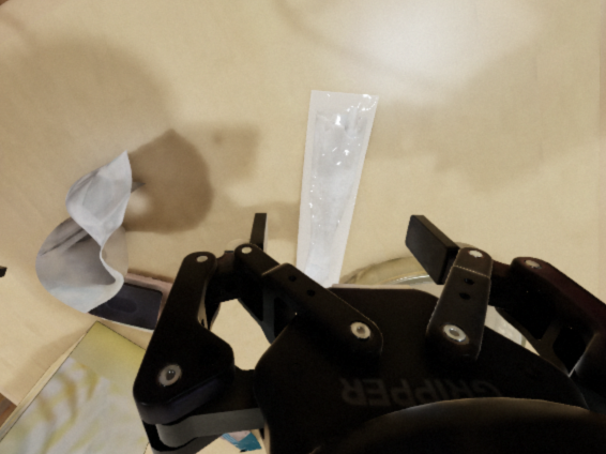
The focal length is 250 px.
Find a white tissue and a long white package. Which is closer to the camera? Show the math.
White tissue: at (84, 271), depth: about 18.7 cm
Long white package: at (320, 202), depth: about 21.8 cm
Depths: 18.7 < 21.8
Closer to the camera: white tissue
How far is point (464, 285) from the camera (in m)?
0.09
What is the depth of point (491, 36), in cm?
18.4
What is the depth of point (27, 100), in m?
0.20
